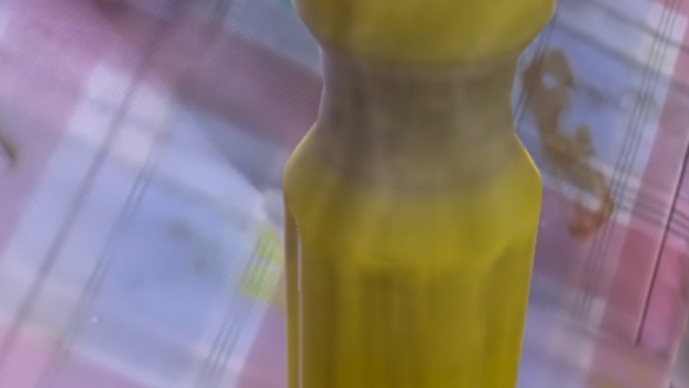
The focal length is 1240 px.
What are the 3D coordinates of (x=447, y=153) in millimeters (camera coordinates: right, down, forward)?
(7, -3, 85)

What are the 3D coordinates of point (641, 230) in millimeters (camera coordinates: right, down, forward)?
(98, 12, 410)

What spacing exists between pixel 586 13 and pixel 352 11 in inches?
14.26

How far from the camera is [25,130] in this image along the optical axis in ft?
1.142

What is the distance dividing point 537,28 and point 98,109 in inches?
11.40

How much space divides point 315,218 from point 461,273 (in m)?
0.011

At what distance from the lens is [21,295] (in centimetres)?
33.5

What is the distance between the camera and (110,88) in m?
0.361

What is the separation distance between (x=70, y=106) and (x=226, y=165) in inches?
1.89

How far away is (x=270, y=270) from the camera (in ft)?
1.188

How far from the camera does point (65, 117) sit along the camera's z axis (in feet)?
1.159

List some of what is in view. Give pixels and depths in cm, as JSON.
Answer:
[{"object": "yellow screwdriver", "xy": [406, 335], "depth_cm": 9.1}]

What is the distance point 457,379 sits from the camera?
0.093 meters

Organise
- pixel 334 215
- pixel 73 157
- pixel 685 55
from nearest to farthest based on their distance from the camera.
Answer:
pixel 334 215 → pixel 73 157 → pixel 685 55

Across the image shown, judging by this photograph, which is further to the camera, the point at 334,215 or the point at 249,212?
the point at 249,212

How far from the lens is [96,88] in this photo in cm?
35.9

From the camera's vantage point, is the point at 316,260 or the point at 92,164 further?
the point at 92,164

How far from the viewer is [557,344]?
1.268 feet
